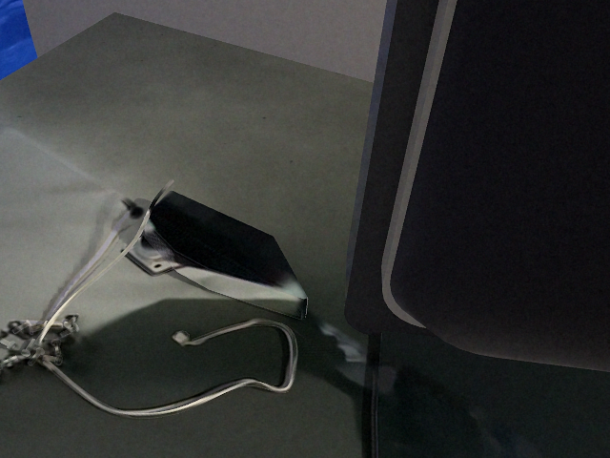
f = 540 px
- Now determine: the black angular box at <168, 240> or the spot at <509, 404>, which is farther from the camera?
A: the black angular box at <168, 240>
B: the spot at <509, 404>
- A
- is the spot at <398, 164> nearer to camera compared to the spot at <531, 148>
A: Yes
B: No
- B
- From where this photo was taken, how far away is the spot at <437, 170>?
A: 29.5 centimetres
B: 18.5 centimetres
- A
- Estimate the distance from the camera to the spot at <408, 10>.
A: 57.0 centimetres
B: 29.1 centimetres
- B
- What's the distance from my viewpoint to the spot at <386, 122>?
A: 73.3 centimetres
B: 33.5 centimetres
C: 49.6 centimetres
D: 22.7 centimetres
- B
